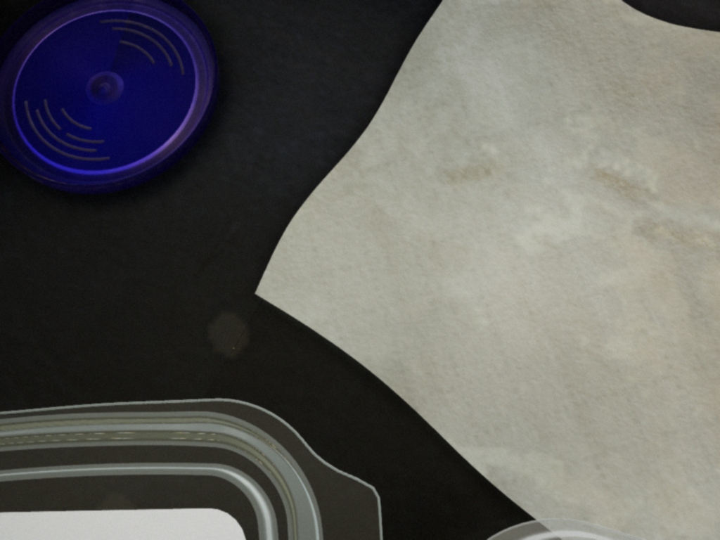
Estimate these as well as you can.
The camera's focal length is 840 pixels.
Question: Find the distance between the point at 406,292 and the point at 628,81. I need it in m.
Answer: 0.110m

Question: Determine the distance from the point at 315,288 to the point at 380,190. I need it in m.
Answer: 0.040m

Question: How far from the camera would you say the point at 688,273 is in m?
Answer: 0.270m

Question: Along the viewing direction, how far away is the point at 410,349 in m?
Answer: 0.266m

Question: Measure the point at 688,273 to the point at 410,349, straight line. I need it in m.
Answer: 0.093m

